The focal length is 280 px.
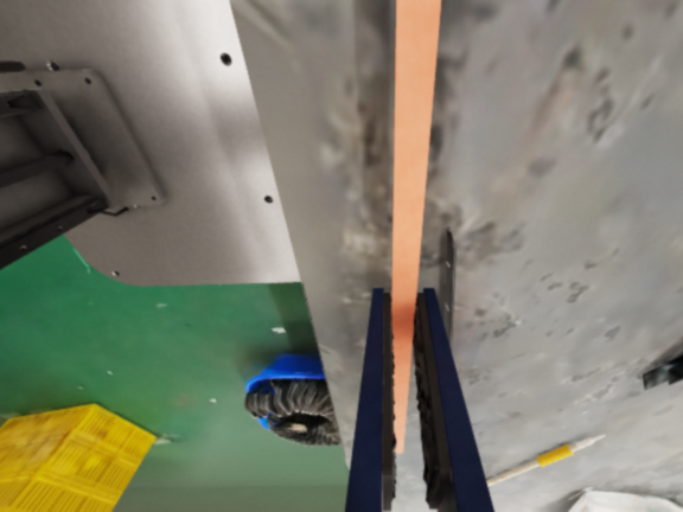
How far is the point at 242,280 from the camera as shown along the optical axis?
572mm

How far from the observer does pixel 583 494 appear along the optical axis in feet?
0.698

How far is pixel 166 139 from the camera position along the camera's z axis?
43.1cm

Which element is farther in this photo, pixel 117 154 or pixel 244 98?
pixel 117 154

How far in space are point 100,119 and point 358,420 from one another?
50.4cm

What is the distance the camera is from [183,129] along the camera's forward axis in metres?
0.419

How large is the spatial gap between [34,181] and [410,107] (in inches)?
19.70

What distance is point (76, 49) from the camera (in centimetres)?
38.4

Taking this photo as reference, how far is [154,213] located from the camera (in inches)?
20.02

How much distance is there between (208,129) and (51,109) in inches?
5.86

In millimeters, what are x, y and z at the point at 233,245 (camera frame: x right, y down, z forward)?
(-173, -16, 526)

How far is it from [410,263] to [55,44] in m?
0.514

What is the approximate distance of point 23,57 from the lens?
15.77 inches

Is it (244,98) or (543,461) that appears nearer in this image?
(543,461)

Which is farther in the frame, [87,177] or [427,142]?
[87,177]

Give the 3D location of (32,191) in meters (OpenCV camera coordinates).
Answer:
(-0.346, -0.074, 0.397)

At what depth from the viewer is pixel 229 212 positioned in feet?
1.596
